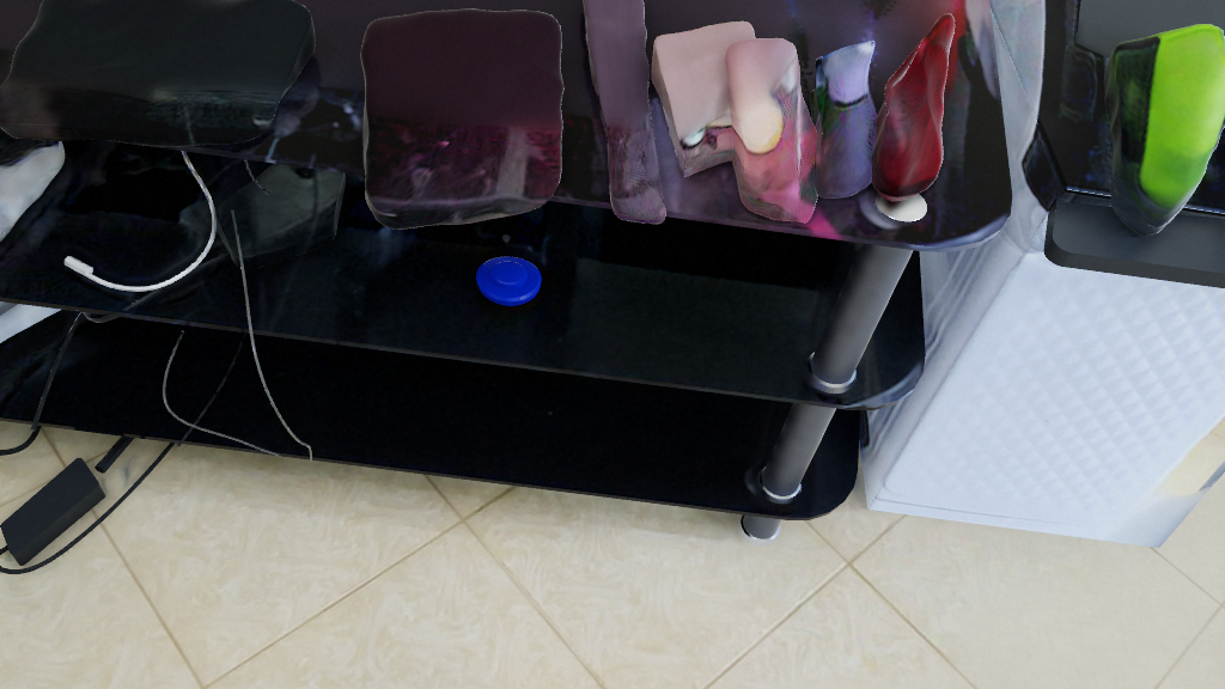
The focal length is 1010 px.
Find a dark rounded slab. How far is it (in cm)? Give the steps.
Pixel: (475, 145)
Endpoints: (363, 121), (562, 114)
Size in pixels = sqrt((562 - 363)^2 + (121 - 114)^2) = 199 px
Actual size: about 13.8 cm
Distance = focal length * actual size / size in pixels = 1010 * 13.8 / 199 = 70.0 cm
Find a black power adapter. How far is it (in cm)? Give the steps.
Pixel: (37, 513)
Endpoints: (35, 494), (65, 529)
Size in pixels = sqrt((65 - 35)^2 + (529 - 494)^2) = 46 px
Actual size: about 4.6 cm
Distance = focal length * actual size / size in pixels = 1010 * 4.6 / 46 = 101.0 cm
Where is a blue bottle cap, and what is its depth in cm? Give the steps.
Pixel: (522, 278)
Endpoints: (477, 281), (540, 281)
Size in pixels = 540 - 477 = 63 px
Actual size: about 5.4 cm
Distance = focal length * actual size / size in pixels = 1010 * 5.4 / 63 = 86.6 cm
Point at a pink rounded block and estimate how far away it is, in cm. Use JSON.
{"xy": [753, 73], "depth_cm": 74.2}
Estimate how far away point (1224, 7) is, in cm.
95.5
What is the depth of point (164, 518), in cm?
102.2
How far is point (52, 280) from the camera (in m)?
0.844
